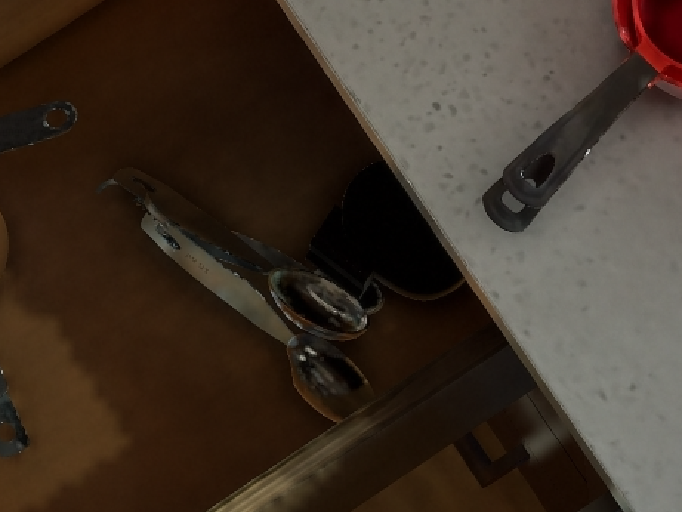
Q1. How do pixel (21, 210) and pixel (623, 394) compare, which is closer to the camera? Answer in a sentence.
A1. That's pixel (623, 394).

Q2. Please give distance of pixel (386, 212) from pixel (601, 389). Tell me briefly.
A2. Looks like 0.198m.

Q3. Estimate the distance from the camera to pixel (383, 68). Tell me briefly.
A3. Looks like 1.046m.

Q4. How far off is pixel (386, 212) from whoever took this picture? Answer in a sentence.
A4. The depth is 1.175m.

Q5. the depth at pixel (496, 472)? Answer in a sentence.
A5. It's roughly 1.619m from the lens.

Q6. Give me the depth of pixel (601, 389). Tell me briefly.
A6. Estimated at 1.007m.

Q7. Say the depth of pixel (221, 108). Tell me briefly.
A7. 1.214m from the camera.

